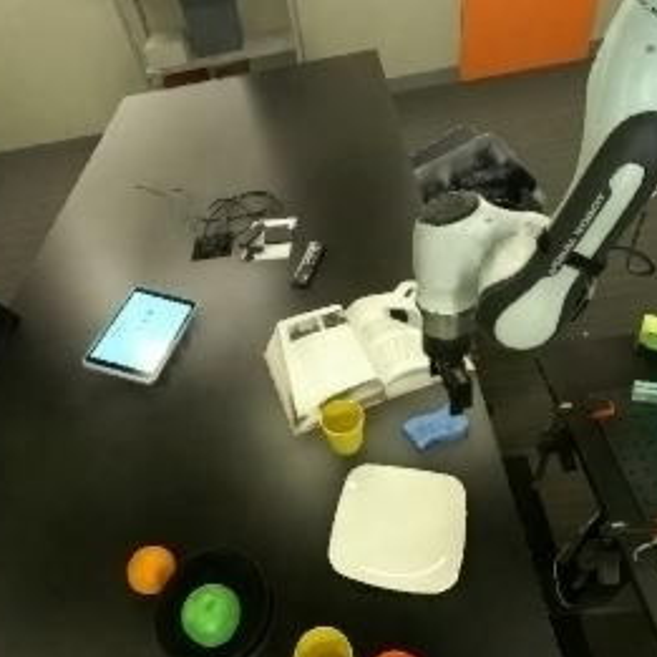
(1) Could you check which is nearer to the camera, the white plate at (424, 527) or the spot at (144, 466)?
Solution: The white plate at (424, 527)
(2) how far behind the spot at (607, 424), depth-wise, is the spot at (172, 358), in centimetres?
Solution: 34.2 cm
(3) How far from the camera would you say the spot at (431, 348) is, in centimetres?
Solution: 73.0 cm
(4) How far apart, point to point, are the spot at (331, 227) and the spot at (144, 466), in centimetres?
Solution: 84.2 cm
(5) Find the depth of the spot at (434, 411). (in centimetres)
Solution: 95.7 cm
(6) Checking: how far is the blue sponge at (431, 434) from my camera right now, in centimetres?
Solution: 89.8 cm
